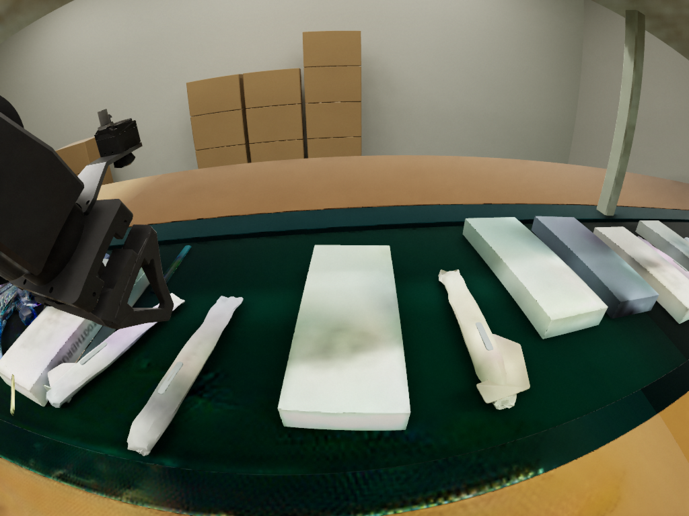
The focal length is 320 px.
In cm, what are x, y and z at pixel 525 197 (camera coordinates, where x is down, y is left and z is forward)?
(-14.8, -44.2, 69.7)

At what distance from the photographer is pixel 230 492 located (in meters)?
0.19

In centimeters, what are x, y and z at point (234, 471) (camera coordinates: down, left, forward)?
(17.7, 9.1, 21.7)

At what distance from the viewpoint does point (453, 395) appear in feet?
0.93

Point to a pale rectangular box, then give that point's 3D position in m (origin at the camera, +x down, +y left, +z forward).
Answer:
[521,261], at (0.004, -0.253, 0.419)

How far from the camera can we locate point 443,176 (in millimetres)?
809

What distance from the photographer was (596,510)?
0.477ft

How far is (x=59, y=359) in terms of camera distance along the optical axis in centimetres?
26.8

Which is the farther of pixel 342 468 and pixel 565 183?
pixel 565 183

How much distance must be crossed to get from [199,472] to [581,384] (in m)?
0.38

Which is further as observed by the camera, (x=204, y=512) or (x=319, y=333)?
(x=319, y=333)

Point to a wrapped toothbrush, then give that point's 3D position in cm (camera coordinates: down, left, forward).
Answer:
[150, 421], at (14.5, 17.2, 22.7)

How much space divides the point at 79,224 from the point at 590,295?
523 mm

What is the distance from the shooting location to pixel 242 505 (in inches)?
7.28

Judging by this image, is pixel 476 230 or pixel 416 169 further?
pixel 416 169

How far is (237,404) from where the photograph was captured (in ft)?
0.91

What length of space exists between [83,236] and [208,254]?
380mm

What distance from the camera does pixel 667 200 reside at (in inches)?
30.97

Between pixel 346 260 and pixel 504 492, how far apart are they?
1.071 feet
